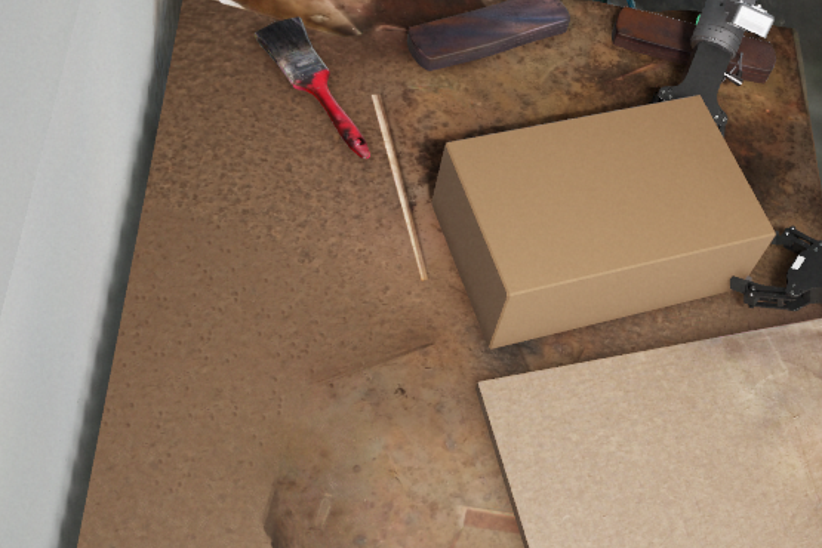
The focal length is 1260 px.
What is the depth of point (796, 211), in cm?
150.5
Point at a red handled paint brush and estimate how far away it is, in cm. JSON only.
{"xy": [291, 42], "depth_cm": 150.7}
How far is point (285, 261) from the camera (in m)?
1.361
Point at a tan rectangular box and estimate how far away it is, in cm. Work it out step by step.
Pixel: (545, 258)
Edge pixels: (450, 250), (744, 179)
Span in the image = √((744 - 450)² + (250 - 179)²) = 302 px
Real span ≈ 32.8 cm
Distance from the camera = focal length × real span / span in the image = 1260 × 32.8 / 302 = 136.8 cm
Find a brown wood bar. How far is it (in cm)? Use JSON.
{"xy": [646, 37], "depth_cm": 158.7}
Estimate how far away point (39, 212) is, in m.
1.026
